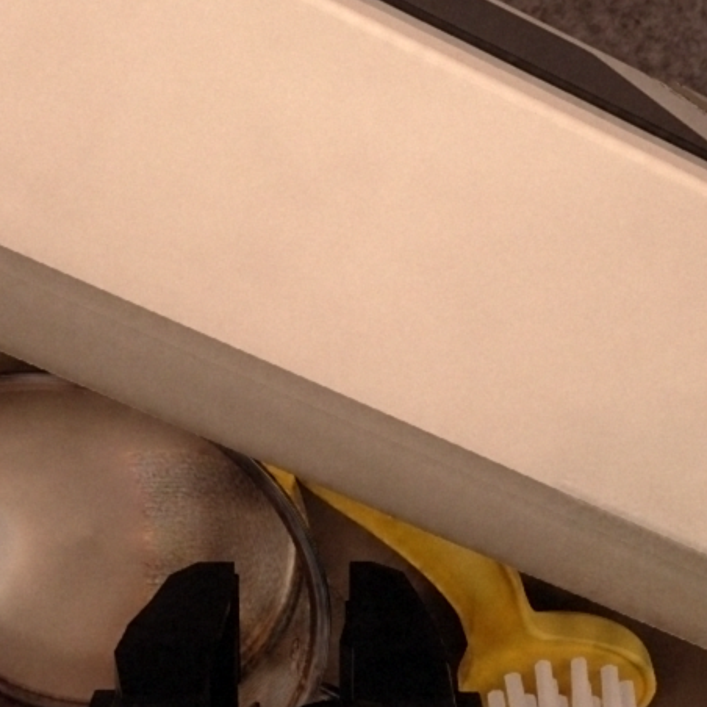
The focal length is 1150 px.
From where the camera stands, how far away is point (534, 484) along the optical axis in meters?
0.161

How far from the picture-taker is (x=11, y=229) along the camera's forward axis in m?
0.148

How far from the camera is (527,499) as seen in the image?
15.9cm

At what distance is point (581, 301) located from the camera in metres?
0.152

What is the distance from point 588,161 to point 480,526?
51mm

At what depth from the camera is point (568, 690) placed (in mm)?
237

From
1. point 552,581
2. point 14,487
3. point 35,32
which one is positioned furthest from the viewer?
point 14,487

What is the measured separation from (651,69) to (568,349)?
665 mm

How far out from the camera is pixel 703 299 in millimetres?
152

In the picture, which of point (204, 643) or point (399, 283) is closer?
point (399, 283)

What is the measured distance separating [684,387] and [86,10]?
0.092 meters

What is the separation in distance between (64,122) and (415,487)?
0.066m

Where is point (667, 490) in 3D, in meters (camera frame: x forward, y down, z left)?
(0.163, 0.019, -0.044)

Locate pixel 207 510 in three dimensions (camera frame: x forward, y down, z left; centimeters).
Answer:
(23.6, 3.2, 3.0)

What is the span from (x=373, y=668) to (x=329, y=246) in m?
0.064

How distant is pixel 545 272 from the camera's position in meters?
0.150

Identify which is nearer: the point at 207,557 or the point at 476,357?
the point at 476,357

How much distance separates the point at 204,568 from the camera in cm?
20.4

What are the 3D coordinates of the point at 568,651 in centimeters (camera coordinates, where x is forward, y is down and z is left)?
(22.7, 5.7, -4.2)

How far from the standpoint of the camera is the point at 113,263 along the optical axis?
0.150 m

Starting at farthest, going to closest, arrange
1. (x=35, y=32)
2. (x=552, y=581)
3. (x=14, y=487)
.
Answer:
1. (x=14, y=487)
2. (x=552, y=581)
3. (x=35, y=32)

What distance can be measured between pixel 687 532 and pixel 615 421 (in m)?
0.021

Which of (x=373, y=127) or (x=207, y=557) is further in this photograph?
(x=207, y=557)
